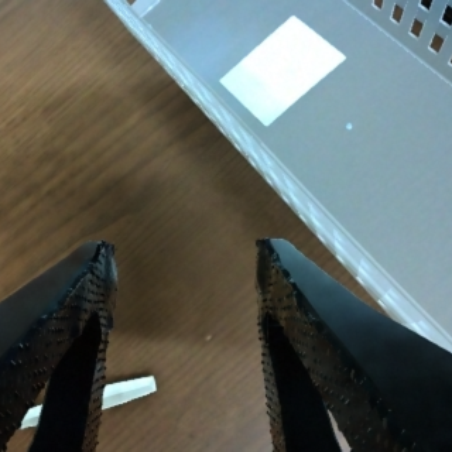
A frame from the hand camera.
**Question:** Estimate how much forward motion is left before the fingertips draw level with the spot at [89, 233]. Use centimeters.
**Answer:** Close to 14.8 centimeters.

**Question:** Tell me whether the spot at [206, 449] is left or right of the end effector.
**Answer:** Right, I think.

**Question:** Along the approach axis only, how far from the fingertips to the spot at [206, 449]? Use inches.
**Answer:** I'd say 1.8 inches.

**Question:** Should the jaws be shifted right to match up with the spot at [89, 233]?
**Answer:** Nope.

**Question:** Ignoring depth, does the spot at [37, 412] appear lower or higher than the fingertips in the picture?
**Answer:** In the picture, the spot at [37, 412] appears lower than the fingertips.

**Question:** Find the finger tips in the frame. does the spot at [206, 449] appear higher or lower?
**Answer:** In the frame, the spot at [206, 449] appears lower than the finger tips.

